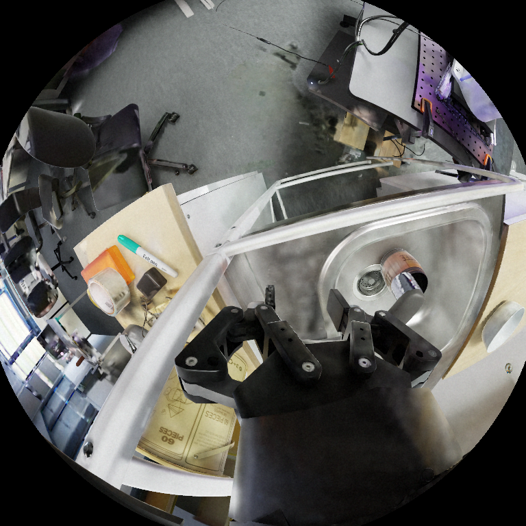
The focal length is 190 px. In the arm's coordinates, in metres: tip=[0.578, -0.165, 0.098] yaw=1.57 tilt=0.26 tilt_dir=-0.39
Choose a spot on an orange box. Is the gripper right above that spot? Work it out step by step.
Orange box: pixel (114, 255)
Spot straight below the gripper: (299, 244)
Error right in the picture ≈ -0.343 m
Error up in the picture ≈ -0.042 m
Picture right, in the arm's axes = (cos(yaw), sin(yaw)) = (cos(1.57), sin(1.57)) = (0.001, 1.000)
Picture up, in the arm's axes = (-sin(yaw), cos(yaw)) = (-1.000, 0.001)
Move = error right · picture right + error up · picture up = -0.343 · (0.001, 1.000) + (-0.042) · (-1.000, 0.001) = (0.042, -0.343) m
Target = tip + move = (0.578, -0.165) + (0.042, -0.343) = (0.620, -0.508) m
Distance to move = √(0.042² + (-0.343)²) = 0.346 m
Lined up (within 0.02 m)? 0.346 ≥ 0.02, so no
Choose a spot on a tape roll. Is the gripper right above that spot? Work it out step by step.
Tape roll: pixel (115, 294)
Spot straight below the gripper: (299, 244)
Error right in the picture ≈ -0.317 m
Error up in the picture ≈ -0.096 m
Picture right, in the arm's axes = (cos(yaw), sin(yaw)) = (cos(1.57), sin(1.57)) = (0.001, 1.000)
Picture up, in the arm's axes = (-sin(yaw), cos(yaw)) = (-1.000, 0.001)
Move = error right · picture right + error up · picture up = -0.317 · (0.001, 1.000) + (-0.096) · (-1.000, 0.001) = (0.096, -0.317) m
Target = tip + move = (0.578, -0.165) + (0.096, -0.317) = (0.674, -0.482) m
Distance to move = √(0.096² + (-0.317)²) = 0.331 m
Lined up (within 0.02 m)? 0.331 ≥ 0.02, so no
